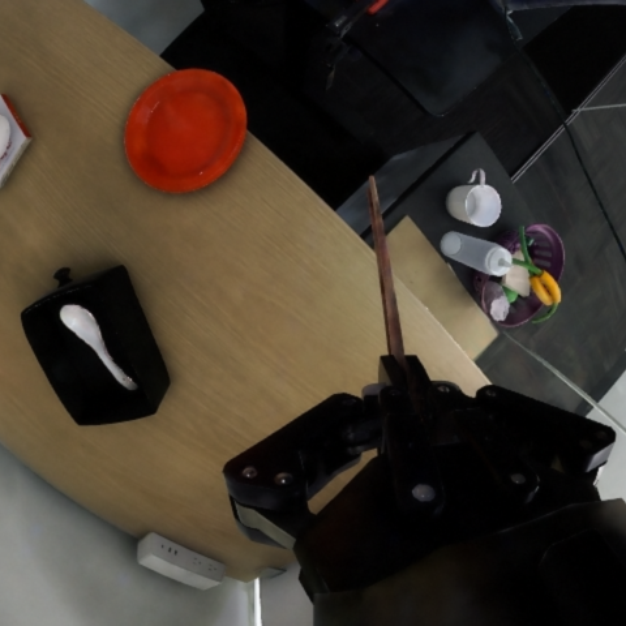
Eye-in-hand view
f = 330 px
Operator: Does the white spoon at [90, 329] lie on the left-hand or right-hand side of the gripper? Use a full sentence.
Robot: The white spoon at [90, 329] is positioned to the gripper's left.
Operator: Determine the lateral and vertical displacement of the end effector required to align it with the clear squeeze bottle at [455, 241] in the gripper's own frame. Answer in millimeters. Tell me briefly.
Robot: Shift 183 mm right and 51 mm up.
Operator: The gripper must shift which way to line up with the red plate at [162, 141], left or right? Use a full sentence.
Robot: To bring the tool in line with the red plate at [162, 141], nudge it left.
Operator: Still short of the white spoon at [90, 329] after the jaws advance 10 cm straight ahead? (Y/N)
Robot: Y.
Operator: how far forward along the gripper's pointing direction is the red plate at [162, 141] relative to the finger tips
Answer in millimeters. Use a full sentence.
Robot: To be level with the red plate at [162, 141], the gripper must still advance 165 mm.
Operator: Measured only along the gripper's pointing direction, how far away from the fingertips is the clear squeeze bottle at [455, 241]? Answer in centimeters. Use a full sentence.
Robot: The clear squeeze bottle at [455, 241] lies ahead of the gripper tips, along the gripper axis, by 40.1 cm.
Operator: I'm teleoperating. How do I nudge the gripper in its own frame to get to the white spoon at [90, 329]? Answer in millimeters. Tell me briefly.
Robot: Go 332 mm left, 33 mm down and 162 mm forward.
